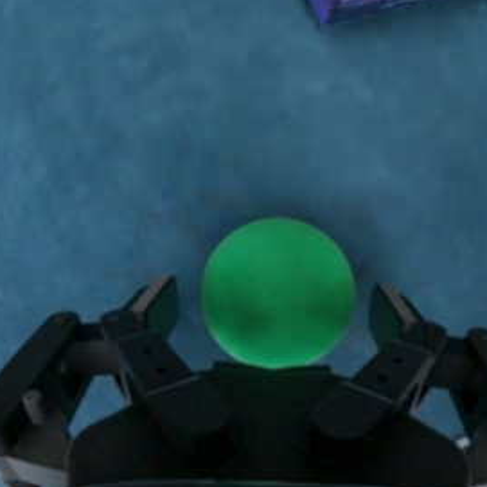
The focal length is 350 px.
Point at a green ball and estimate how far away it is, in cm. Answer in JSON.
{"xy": [259, 301], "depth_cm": 11.1}
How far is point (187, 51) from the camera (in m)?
0.145
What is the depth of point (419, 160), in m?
0.159
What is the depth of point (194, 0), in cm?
13.9
